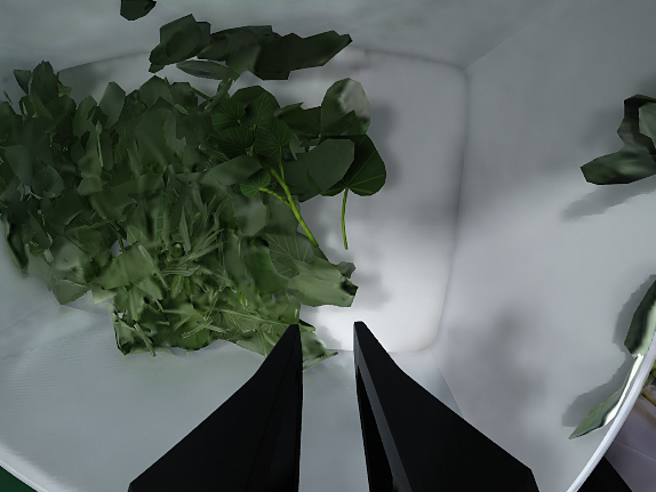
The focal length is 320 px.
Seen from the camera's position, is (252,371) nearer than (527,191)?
No

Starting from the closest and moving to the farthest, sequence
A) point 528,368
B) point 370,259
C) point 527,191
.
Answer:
point 528,368
point 527,191
point 370,259

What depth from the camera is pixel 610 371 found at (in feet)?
0.381

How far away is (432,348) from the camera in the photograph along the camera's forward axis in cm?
39.6

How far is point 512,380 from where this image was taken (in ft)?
0.699

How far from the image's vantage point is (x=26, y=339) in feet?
0.924

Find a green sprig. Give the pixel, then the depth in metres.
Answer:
(257,111), 0.276 metres

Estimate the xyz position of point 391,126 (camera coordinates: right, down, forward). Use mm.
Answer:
(74, -138, 347)

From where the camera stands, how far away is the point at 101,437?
193 mm

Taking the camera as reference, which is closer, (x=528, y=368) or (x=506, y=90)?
(x=528, y=368)

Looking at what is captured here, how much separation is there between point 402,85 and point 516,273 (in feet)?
0.802

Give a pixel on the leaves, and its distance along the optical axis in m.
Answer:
[167,179], 0.288 m

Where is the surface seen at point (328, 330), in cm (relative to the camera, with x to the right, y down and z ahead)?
(0.1, 10.8, 40.0)

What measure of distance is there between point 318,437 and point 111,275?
332mm

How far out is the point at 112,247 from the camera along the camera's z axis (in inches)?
14.73

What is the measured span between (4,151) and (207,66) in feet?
0.987

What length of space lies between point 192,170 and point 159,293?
5.77 inches

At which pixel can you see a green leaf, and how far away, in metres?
(366, 172), 0.287 metres

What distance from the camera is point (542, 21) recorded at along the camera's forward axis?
0.165m

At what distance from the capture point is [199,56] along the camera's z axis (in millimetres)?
297
